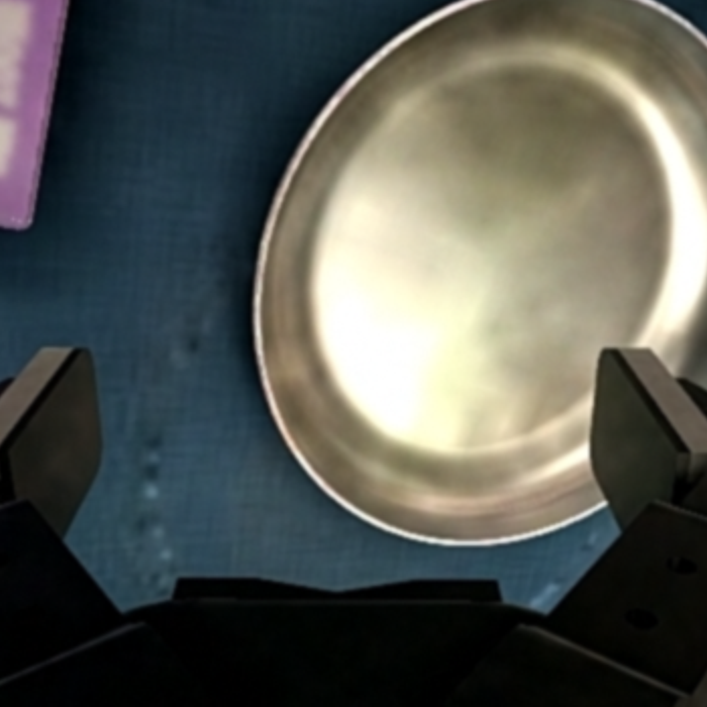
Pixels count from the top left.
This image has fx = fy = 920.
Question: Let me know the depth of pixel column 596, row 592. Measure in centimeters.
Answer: approx. 7.6 centimeters

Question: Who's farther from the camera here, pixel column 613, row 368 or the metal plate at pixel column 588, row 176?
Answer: the metal plate at pixel column 588, row 176

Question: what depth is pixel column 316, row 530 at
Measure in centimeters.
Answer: approx. 24.2 centimeters

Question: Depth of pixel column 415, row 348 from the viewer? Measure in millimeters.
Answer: approx. 230 millimeters

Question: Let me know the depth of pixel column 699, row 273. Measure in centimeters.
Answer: approx. 24.9 centimeters

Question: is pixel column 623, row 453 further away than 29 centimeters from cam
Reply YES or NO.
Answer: NO

